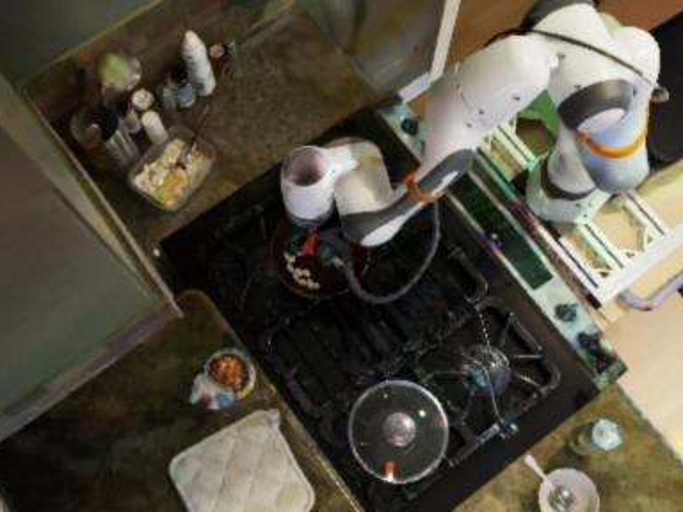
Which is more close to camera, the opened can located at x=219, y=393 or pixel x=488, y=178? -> The opened can located at x=219, y=393
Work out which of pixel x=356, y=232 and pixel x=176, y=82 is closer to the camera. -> Pixel x=356, y=232
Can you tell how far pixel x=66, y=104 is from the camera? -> Approx. 1.61 m
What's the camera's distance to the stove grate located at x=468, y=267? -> Approx. 1.66 m
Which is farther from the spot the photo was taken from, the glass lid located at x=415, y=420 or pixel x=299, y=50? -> Pixel x=299, y=50
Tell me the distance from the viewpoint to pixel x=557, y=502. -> Approx. 1.54 m
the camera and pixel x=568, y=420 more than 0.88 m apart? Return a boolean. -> True
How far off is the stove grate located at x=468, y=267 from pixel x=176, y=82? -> Approx. 0.73 m
